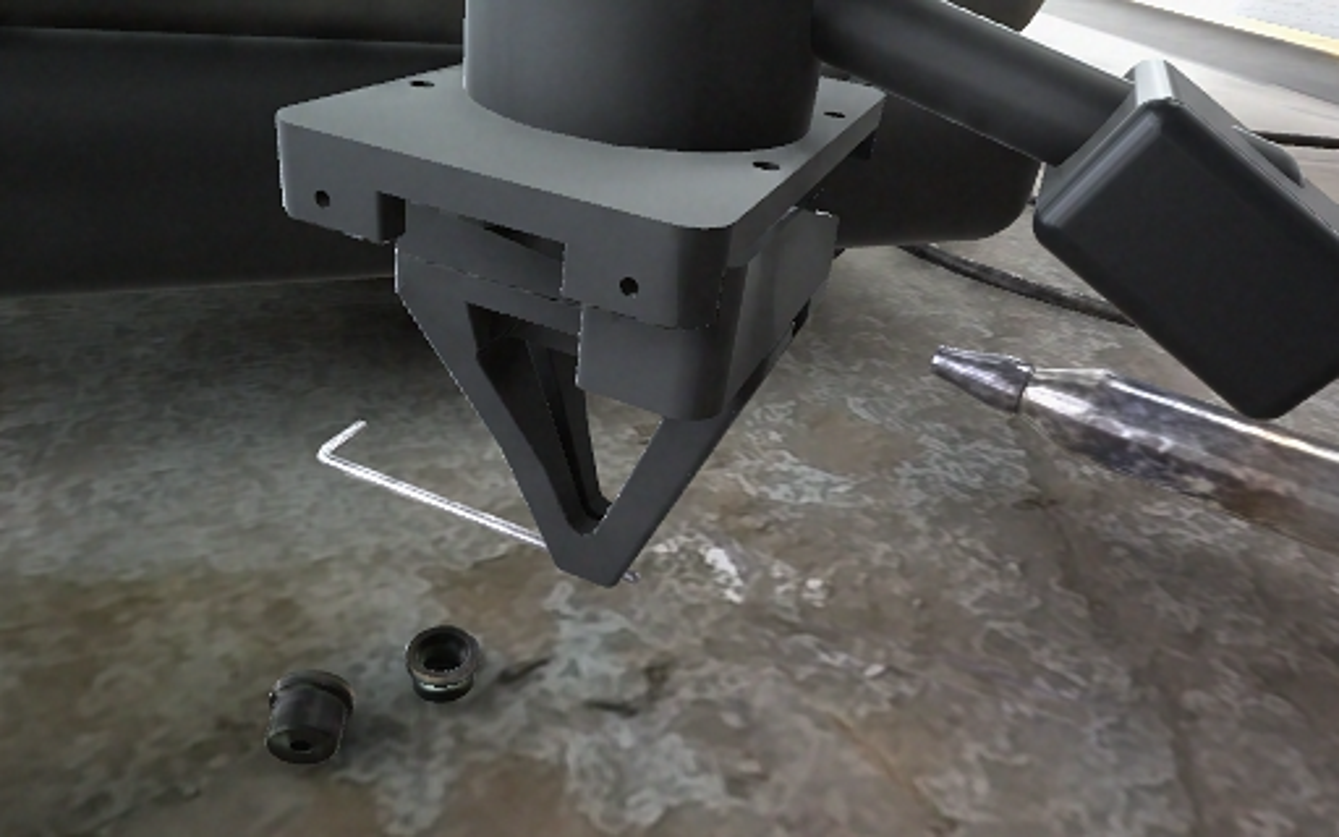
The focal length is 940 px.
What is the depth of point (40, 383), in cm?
30.3
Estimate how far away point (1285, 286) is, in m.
0.113
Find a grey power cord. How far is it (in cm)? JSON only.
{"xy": [1107, 307], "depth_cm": 45.7}
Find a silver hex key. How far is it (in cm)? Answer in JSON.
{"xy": [359, 472], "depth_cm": 22.2}
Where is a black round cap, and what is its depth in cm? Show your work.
Pixel: (309, 694)
Edge pixels: (304, 763), (315, 670)
Size in the image = √((315 − 304)² + (763 − 670)²) = 94 px
Real size ≈ 1.9 cm
Distance from the camera = focal length × real size ÷ size in the image = 940 × 1.9 ÷ 94 = 19.0 cm
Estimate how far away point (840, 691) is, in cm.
23.2
